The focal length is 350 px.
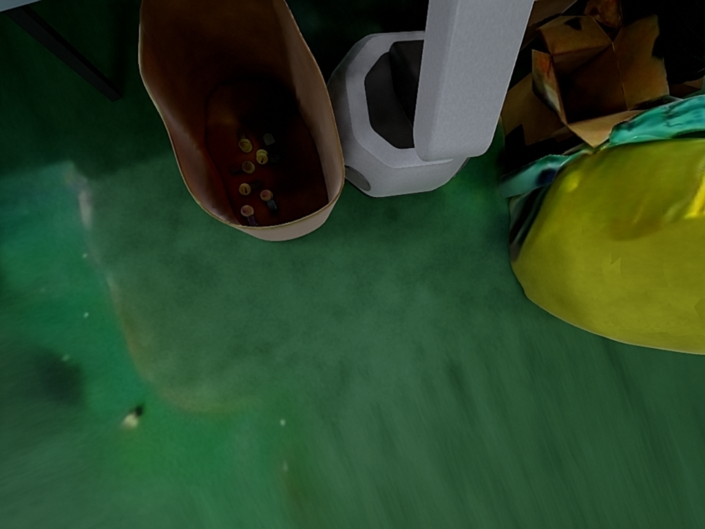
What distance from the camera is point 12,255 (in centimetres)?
124.7

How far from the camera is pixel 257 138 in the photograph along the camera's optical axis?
134.9 cm

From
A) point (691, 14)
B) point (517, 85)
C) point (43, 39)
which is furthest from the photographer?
point (517, 85)

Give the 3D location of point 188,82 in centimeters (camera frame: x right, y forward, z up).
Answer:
(-53.1, 112.2, 58.8)

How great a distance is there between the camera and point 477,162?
1.483 metres

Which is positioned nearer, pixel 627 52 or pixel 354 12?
pixel 627 52

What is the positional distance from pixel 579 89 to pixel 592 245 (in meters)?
0.680

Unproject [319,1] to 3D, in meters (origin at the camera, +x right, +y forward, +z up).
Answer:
(-0.130, 1.382, 1.049)

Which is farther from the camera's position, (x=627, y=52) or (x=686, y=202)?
(x=627, y=52)

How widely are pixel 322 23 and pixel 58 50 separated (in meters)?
0.893

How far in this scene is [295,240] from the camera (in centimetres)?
138.4

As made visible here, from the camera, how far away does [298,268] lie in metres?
1.387

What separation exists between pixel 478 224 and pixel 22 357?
1822mm

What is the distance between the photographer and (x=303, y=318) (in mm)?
1392

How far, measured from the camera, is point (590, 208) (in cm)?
110.3

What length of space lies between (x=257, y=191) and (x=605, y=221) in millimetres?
1196

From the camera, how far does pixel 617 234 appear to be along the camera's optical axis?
1.057 meters
